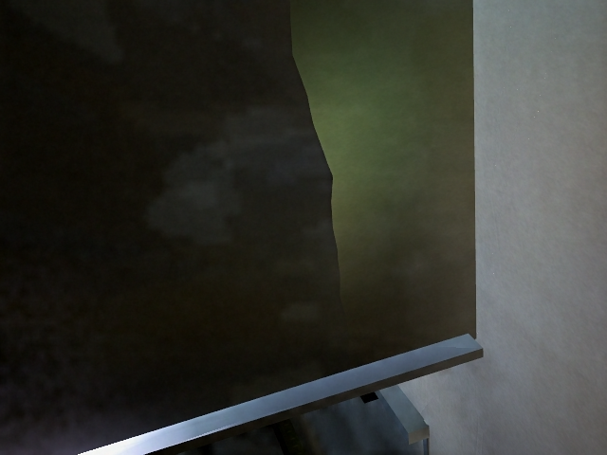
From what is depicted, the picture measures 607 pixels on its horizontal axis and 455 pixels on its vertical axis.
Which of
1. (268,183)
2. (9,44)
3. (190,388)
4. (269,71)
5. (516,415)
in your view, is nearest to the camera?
(9,44)

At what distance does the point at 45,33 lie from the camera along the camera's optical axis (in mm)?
329

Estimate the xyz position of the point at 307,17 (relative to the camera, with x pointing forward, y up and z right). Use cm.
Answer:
(36.7, 11.6, 0.2)

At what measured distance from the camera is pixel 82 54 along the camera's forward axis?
0.338 metres

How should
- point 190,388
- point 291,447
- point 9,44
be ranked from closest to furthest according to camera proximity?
point 9,44, point 190,388, point 291,447

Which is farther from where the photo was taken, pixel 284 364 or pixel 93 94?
pixel 284 364

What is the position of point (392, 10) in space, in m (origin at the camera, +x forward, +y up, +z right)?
(0.381, 0.124, 0.051)

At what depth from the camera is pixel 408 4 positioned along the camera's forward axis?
0.382m

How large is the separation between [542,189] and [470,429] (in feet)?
0.849

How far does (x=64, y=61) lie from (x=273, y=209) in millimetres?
143

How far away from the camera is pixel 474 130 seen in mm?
427

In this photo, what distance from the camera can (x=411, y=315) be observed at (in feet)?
1.540

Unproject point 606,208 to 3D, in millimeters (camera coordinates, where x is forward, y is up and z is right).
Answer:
(324, 9, 148)

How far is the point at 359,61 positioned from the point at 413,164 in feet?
0.253

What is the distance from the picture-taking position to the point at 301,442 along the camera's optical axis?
4.787ft

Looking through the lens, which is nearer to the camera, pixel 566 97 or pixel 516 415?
pixel 566 97

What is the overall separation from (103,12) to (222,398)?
253mm

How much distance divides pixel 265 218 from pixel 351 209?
57 mm

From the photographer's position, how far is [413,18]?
386 millimetres

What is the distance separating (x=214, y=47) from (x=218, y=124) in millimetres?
42

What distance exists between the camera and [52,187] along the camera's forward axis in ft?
1.176

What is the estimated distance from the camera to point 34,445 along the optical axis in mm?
414

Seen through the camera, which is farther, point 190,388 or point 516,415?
point 516,415
